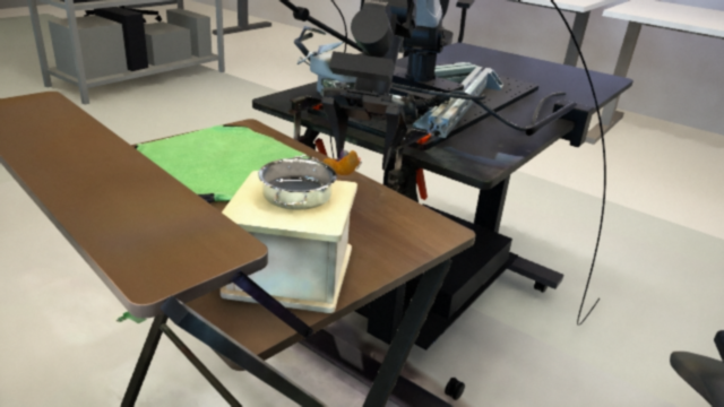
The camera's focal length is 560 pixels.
The estimated depth of the spot at column 499, row 184 from the camera is 187.5 cm.
Of the silver pot near column 284, row 174 and the spot at column 588, row 332, the shallower in depth is the silver pot near column 284, row 174.
The orange toy near column 344, row 159 is at a depth of 91.2 cm.
The distance from the camera to the spot at column 419, row 176 comes out to 114.4 cm.
The distance separating the orange toy near column 344, row 159 and the silver pot near column 284, row 174 is roughly 17.1 cm.
